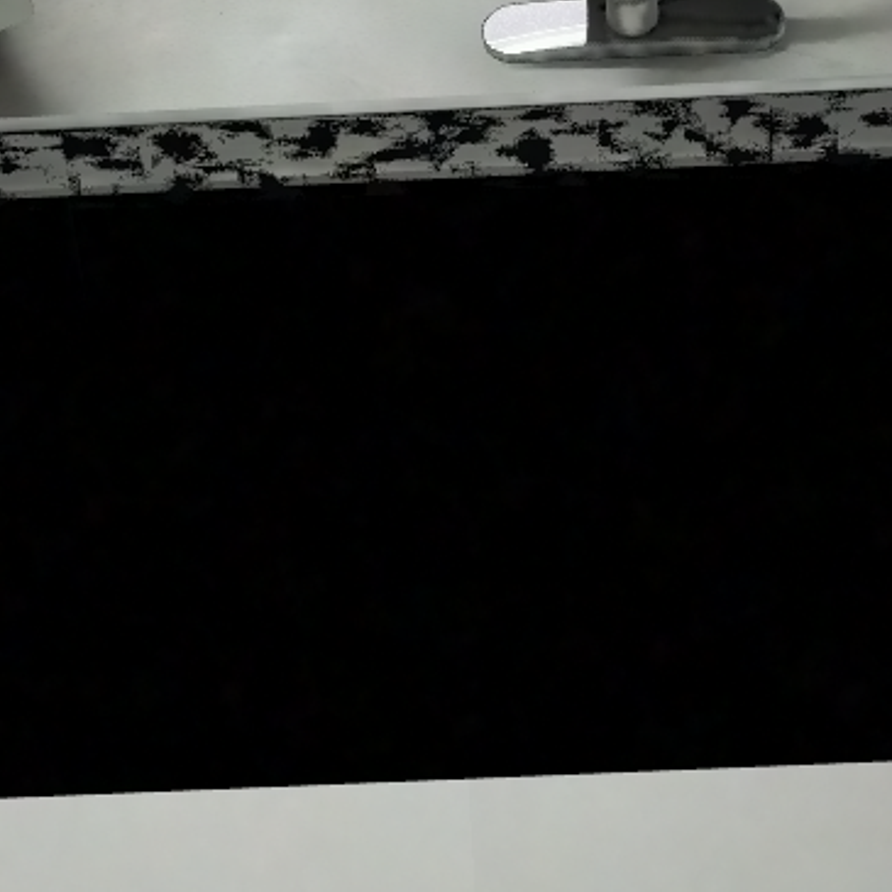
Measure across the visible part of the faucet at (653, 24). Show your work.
Real size ≈ 25.6 cm
Endpoints: (481, 32), (784, 18)
Apparent size = √((784 − 481)² + (32 − 18)²) = 303 px
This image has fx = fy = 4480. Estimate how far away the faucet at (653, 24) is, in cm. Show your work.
Depth = focal length × real size / apparent size = 4480 × 25.6 / 303 = 378.5 cm
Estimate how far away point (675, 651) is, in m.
4.440
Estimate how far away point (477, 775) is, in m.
4.368
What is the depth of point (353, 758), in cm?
438.8
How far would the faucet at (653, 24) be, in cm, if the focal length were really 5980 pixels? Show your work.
Depth = focal length × real size / apparent size = 5980 × 25.6 / 303 = 505.2 cm
